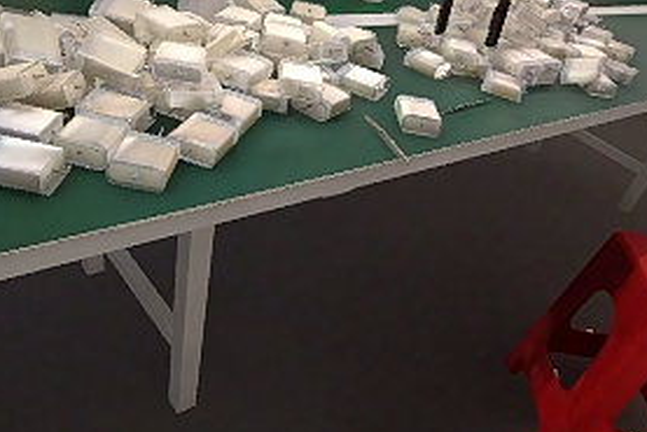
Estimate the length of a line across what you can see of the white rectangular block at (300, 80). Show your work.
Real size ≈ 4.2 cm
Opposite edges: (278, 77), (322, 84)
Size in pixels = √((322 - 278)² + (84 - 77)²) = 45 px
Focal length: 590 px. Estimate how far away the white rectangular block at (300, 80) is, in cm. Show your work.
Depth = focal length × real size / size in pixels = 590 × 4.2 / 45 = 55.1 cm
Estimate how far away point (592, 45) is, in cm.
87.0
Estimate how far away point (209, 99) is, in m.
0.498
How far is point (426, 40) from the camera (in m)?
0.769
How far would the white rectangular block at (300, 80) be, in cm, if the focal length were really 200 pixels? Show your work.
Depth = focal length × real size / size in pixels = 200 × 4.2 / 45 = 18.7 cm
